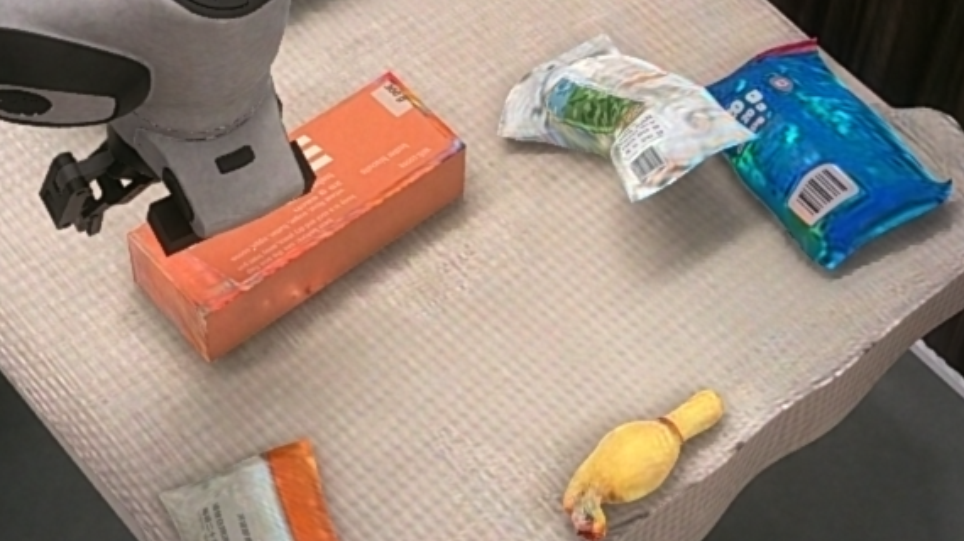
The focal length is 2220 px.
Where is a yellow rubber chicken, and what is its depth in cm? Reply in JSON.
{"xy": [621, 479], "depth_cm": 137.8}
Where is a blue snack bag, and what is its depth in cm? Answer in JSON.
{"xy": [802, 122], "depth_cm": 155.1}
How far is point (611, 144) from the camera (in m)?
1.555
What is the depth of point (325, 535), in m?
1.370
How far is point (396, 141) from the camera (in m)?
1.504
